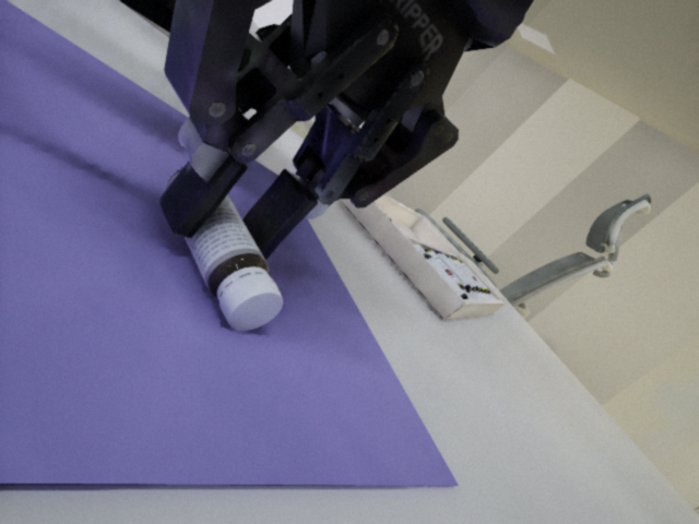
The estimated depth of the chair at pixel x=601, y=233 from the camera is 1.561m.
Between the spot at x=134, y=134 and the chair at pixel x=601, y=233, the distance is 1.643m.
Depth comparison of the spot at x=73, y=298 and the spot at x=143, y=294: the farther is the spot at x=143, y=294.
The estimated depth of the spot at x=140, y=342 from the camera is 0.132m.
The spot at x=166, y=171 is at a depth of 0.227m.
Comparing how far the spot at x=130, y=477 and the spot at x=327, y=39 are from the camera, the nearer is the spot at x=130, y=477.
